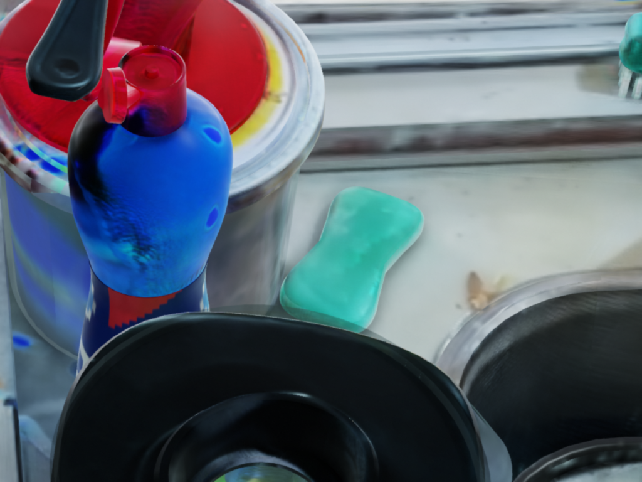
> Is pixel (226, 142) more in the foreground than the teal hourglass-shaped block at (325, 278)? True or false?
true
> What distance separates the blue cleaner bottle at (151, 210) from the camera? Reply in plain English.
Looking through the camera, the blue cleaner bottle at (151, 210) is about 104.8 cm away.
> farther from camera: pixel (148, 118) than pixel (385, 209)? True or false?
false
